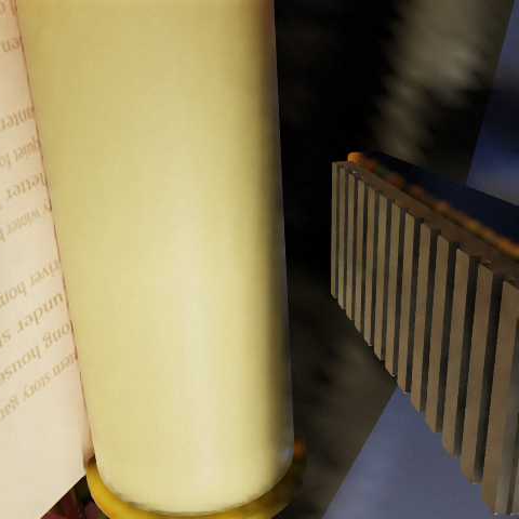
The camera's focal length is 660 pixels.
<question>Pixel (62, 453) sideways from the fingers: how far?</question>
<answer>1.9cm left</answer>
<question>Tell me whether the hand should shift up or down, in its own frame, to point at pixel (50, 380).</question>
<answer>down</answer>
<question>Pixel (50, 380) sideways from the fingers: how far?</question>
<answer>2.0cm left</answer>
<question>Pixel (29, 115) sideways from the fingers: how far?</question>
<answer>2.1cm left</answer>
